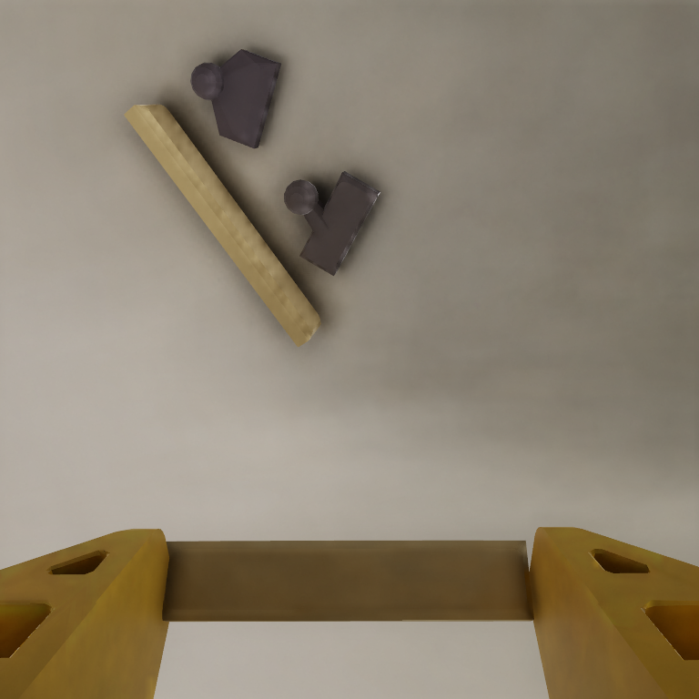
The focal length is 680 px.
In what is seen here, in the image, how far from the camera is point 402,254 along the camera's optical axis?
0.430 ft

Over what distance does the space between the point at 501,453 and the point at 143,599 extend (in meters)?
0.080

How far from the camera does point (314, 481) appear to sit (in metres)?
0.153

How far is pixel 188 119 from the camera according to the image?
13.0 centimetres

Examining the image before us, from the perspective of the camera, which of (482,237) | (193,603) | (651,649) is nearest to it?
(651,649)

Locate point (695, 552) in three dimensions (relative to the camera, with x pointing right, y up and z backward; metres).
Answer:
(0.071, -0.042, -0.140)

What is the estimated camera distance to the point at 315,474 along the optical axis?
6.00 inches

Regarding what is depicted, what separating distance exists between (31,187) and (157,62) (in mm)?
39

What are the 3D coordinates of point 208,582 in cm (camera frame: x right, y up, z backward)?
(-2.0, -3.3, -9.6)

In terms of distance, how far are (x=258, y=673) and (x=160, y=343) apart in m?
0.092

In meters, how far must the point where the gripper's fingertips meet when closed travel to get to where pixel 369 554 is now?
0.004

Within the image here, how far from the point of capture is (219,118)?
125 mm

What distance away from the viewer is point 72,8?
127mm

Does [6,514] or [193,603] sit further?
[6,514]

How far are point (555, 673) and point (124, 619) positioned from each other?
0.178ft

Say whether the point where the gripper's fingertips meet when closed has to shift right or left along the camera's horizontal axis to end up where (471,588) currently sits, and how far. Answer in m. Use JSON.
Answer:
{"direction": "right", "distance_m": 0.018}

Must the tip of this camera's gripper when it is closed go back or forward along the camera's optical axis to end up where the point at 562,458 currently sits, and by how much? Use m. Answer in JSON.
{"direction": "forward", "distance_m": 0.043}

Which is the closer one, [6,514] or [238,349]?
[238,349]

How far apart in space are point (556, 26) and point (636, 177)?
0.029m

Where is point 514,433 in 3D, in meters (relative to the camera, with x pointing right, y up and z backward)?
(0.034, -0.017, -0.139)

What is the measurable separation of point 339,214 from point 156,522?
9.0 cm

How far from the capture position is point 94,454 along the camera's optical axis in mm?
163

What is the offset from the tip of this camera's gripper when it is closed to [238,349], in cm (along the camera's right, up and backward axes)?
(-2.3, 2.9, -4.9)

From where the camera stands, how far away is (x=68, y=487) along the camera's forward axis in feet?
0.551

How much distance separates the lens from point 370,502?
0.499 feet

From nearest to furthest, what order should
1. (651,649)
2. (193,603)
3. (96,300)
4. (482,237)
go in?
(651,649) < (193,603) < (482,237) < (96,300)

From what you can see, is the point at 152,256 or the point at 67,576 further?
the point at 152,256
